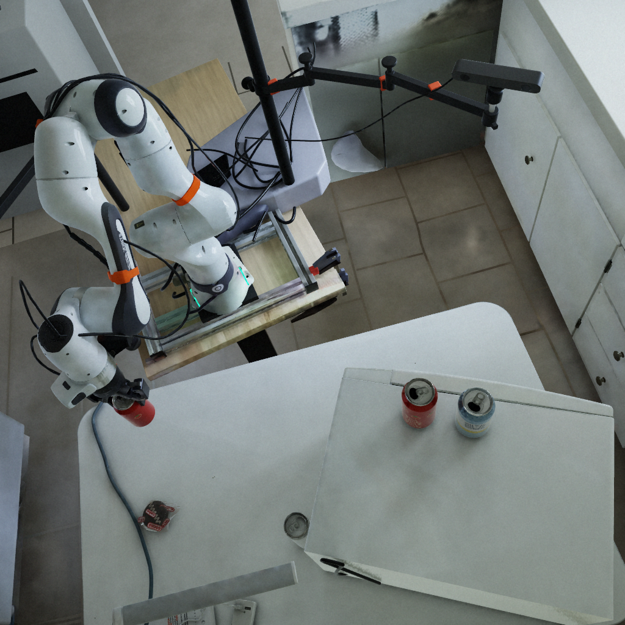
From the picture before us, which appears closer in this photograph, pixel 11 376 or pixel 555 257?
pixel 555 257

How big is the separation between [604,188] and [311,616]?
1399 mm

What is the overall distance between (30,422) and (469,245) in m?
1.985

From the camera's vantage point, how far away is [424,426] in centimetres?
118.3

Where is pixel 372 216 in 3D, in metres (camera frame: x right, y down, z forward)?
(0.272, -0.433, 2.772)

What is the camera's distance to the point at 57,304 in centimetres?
118.7

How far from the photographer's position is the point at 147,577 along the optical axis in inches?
56.56

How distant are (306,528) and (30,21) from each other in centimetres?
220.3

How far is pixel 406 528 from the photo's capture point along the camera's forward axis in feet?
3.640

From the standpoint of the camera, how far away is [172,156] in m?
1.312

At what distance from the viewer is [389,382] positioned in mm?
1252

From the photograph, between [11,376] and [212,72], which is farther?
[11,376]

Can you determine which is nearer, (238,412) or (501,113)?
(238,412)

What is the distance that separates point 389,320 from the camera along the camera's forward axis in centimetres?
250.7

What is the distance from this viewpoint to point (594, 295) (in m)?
1.984

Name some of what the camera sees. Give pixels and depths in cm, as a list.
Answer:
- brown wrapped snack [149,520]: 146.3 cm
- dark blue power cable [146,552]: 143.2 cm
- red can [415,412]: 111.1 cm
- light blue can [476,403]: 108.2 cm

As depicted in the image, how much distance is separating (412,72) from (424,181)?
0.576 metres

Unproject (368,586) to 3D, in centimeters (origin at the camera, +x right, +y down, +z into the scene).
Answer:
(12.5, 60.8, 135.8)
